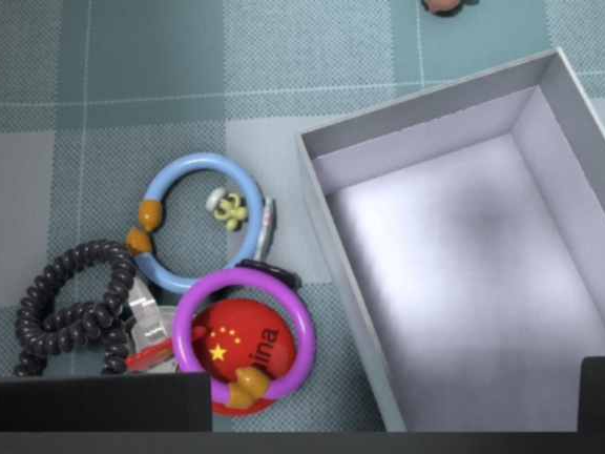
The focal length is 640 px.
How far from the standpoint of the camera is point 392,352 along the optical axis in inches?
9.81

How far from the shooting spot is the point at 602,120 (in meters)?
0.280

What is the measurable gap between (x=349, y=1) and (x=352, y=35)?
0.019 metres

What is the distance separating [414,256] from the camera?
261 millimetres

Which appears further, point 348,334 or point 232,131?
point 232,131

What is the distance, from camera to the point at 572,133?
0.225m

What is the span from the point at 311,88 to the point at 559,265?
5.21 inches

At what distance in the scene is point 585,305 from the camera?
0.251m

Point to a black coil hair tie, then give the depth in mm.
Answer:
(127, 270), 237 mm

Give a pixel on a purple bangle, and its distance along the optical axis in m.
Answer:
[254,274], 0.247 m

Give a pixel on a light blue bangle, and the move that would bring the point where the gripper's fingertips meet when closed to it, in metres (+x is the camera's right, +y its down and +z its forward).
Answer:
(148, 214), offset (-0.078, -0.035, 0.157)

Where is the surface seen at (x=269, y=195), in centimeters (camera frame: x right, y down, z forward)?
(-1.4, -1.3, 26.9)

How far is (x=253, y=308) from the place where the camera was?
253 millimetres

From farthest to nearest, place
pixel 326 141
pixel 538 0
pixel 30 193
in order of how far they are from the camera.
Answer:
pixel 538 0 → pixel 30 193 → pixel 326 141

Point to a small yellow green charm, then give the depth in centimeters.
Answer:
(218, 197), 26.3 centimeters

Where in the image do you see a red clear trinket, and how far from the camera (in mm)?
(154,348), 231 mm

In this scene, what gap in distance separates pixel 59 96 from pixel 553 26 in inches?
9.05

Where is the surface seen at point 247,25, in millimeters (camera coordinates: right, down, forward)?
(-26, -94, 302)

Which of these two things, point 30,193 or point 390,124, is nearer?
point 390,124

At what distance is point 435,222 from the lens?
26.5 cm

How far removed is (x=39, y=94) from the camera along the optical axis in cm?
29.5

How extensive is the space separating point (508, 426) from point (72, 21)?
262 millimetres
